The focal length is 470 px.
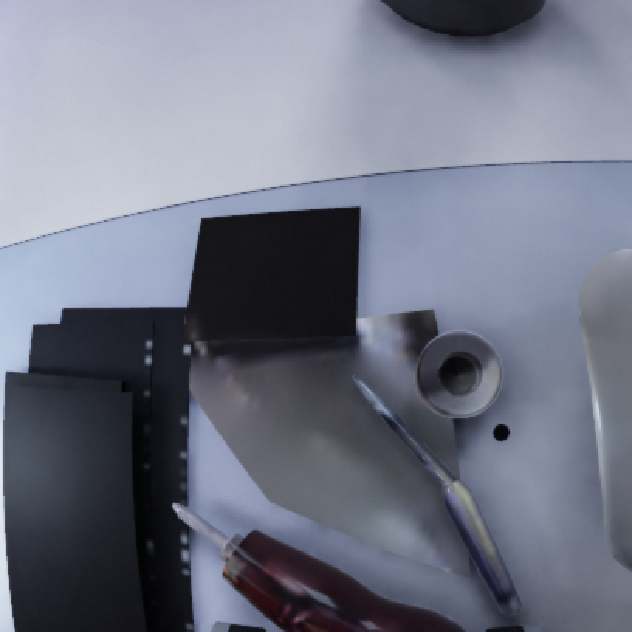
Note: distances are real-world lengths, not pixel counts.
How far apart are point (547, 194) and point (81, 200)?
17.8 cm

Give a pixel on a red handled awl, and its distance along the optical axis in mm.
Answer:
(352, 631), 100 mm

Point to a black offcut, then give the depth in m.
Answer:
(243, 278), 0.150 m

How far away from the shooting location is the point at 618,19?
153 millimetres

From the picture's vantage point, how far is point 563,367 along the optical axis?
0.13m

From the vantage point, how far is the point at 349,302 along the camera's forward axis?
0.14 metres

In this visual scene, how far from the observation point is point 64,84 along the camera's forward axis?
0.639 ft

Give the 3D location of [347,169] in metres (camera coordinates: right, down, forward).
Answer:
(0.010, -0.050, 0.154)

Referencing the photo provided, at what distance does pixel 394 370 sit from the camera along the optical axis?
0.14 meters

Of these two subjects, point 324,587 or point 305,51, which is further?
point 305,51

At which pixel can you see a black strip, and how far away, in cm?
(61, 521), 13.5 cm

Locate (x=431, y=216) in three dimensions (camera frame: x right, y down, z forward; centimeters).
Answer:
(3.7, -3.3, 14.5)

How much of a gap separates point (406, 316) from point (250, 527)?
0.267 feet

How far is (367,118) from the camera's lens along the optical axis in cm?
15.8

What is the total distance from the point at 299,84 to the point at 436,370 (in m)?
0.12

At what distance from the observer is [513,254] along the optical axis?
0.14 m

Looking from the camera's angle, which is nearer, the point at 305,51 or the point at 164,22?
the point at 305,51

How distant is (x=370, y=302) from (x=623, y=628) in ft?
0.46

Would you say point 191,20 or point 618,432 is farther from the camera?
point 191,20

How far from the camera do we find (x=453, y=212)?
14.4 cm
